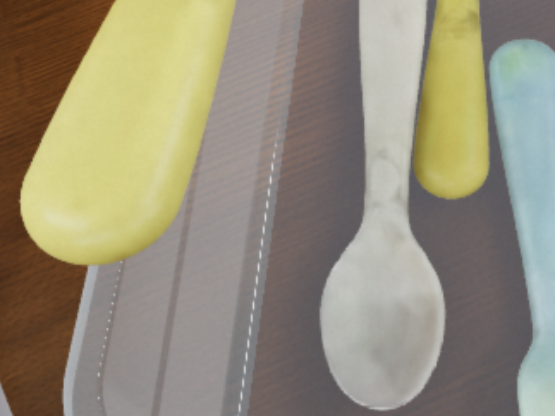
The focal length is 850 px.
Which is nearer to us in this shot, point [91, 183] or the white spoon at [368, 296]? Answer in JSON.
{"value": "point [91, 183]"}
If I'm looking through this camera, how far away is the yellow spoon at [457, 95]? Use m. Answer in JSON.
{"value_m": 0.265}
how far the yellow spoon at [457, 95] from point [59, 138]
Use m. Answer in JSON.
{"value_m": 0.172}
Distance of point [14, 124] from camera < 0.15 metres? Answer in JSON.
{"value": false}
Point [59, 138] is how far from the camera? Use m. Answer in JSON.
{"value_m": 0.118}
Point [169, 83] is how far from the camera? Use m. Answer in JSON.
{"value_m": 0.122}
